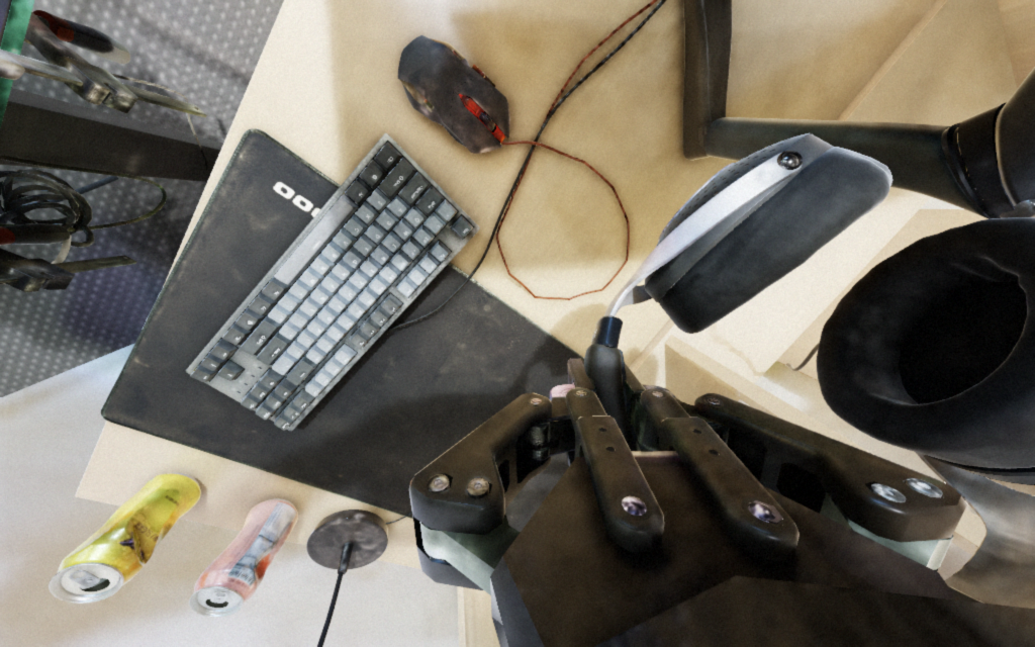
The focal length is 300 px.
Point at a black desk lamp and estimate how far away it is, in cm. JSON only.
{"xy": [348, 539], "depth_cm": 49.4}
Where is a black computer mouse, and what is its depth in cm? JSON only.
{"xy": [467, 105], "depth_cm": 30.3}
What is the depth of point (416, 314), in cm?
40.0
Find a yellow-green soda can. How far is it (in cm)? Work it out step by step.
Pixel: (98, 574)
Edges: (108, 520), (146, 562)
Size in the image = √((146 - 108)² + (562 - 520)²) = 57 px
Physical size ≈ 6.7 cm
Depth = focal length · physical size / size in the image = 300 · 6.7 / 57 = 35.3 cm
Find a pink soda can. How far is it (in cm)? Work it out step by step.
Pixel: (212, 587)
Edges: (228, 546), (264, 574)
Size in the image = √((264 - 228)² + (574 - 546)²) = 46 px
Physical size ≈ 5.9 cm
Depth = focal length · physical size / size in the image = 300 · 5.9 / 46 = 38.5 cm
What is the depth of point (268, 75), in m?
0.292
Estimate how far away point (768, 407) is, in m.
0.326
